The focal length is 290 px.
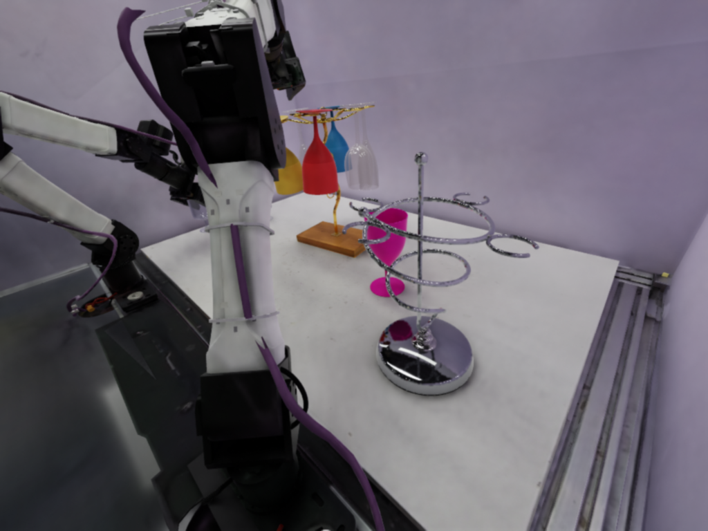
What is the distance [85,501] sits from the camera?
0.332 m

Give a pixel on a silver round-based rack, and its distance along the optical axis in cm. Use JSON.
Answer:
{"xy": [437, 364], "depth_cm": 42.7}

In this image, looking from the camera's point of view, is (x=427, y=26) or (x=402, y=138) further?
(x=402, y=138)

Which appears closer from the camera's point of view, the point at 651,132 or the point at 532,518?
the point at 532,518

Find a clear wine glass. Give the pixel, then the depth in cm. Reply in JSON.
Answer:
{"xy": [361, 166], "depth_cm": 66.8}

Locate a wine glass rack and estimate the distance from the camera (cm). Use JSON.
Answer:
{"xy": [324, 230], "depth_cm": 88.4}

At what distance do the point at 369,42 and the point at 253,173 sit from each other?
2.687 feet

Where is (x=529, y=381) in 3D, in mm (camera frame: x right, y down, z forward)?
(251, 166, 420)

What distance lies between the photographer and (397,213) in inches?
23.22

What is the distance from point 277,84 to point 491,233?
1.678ft

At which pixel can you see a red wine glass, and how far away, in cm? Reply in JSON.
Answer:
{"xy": [314, 178], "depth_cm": 64.1}

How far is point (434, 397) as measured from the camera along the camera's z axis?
1.344 feet

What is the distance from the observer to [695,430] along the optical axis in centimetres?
29.5

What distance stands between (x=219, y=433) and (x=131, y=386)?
0.311 m

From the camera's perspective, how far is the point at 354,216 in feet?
3.365

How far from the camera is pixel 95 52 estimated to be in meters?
0.750

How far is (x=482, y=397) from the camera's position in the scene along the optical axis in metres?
0.405

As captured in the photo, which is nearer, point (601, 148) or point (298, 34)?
point (601, 148)

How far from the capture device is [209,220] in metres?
0.277

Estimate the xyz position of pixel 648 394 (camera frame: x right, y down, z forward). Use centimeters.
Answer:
(44.7, 19.6, 44.7)

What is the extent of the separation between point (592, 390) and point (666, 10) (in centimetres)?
62.8
